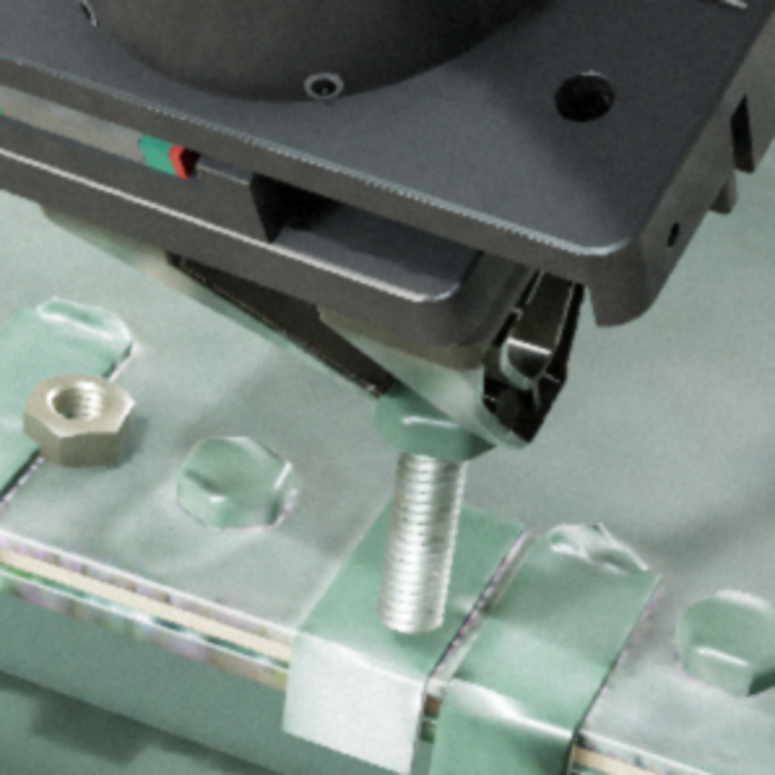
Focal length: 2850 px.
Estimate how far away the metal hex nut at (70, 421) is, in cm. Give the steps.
Actual span: about 1.6 cm
Endpoints: (24, 421), (132, 421)
Span in pixels = 132 - 24 = 108 px
Distance = focal length * actual span / span in pixels = 2850 * 1.6 / 108 = 42.2 cm
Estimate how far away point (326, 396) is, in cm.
44.9
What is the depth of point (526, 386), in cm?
36.2
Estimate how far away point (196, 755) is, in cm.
50.3
